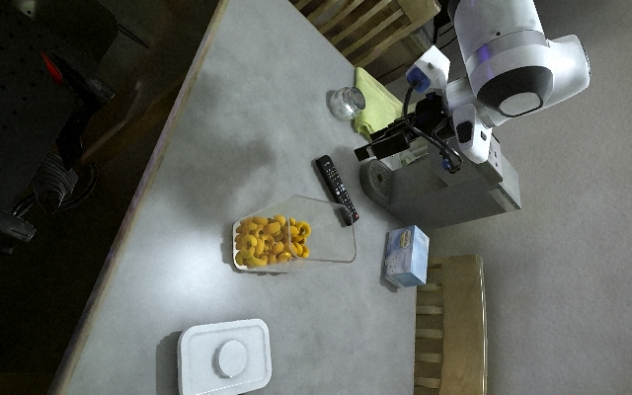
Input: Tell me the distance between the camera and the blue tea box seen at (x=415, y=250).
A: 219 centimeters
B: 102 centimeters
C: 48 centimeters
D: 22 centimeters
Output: B: 102 centimeters
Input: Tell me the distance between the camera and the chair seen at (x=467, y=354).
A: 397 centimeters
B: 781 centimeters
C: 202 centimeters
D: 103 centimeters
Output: D: 103 centimeters
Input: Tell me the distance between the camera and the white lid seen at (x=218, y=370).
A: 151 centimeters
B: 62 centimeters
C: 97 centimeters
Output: B: 62 centimeters
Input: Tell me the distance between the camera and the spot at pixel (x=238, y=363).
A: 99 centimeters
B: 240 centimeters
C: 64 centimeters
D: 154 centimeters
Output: C: 64 centimeters
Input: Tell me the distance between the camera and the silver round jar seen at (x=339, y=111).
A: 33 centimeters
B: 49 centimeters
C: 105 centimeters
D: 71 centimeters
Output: C: 105 centimeters
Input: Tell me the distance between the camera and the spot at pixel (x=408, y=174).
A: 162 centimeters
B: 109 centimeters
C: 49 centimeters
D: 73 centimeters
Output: B: 109 centimeters
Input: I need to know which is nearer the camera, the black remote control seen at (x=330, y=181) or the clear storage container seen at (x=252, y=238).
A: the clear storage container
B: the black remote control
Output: A: the clear storage container
